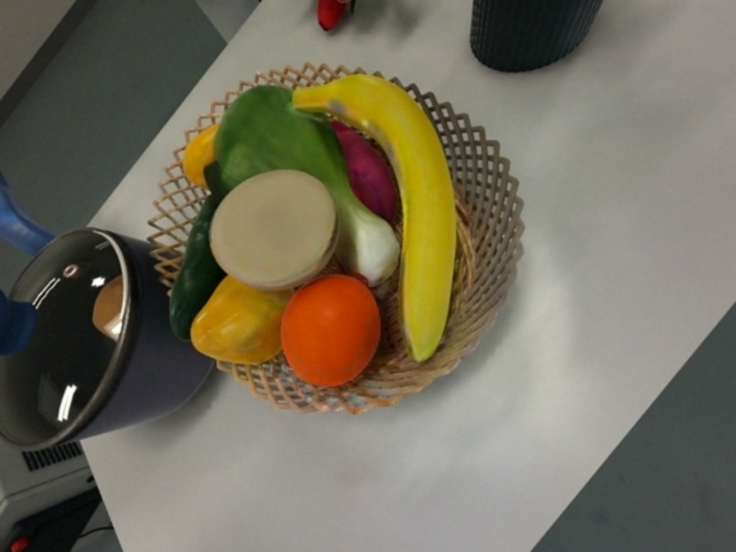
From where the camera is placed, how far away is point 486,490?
17.2cm

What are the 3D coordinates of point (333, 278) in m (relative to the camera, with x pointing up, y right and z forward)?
(-0.002, -0.022, 0.162)

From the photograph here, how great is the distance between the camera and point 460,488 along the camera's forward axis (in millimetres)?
176

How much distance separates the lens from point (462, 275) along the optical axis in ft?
0.588

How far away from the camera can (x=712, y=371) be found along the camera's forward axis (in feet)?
2.249

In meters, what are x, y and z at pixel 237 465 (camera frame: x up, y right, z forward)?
(-0.170, -0.118, 0.228)

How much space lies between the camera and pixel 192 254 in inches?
7.59

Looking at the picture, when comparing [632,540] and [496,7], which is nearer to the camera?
[496,7]

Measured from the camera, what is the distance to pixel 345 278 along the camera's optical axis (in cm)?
16.7

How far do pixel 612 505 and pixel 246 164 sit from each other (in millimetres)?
1147

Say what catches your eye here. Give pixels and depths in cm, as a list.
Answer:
- yellow banana (419, 153): 15.6 cm
- orange fruit (321, 351): 13.7 cm
- beige dome (269, 207): 15.8 cm
- cookware (42, 361): 17.6 cm

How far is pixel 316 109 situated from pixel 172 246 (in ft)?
0.581

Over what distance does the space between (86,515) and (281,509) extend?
139.1 cm

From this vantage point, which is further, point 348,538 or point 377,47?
point 377,47

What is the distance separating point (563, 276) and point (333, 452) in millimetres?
224

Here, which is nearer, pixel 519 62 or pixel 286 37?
pixel 519 62

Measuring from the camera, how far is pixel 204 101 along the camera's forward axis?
357 mm

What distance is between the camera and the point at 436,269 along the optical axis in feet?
0.477
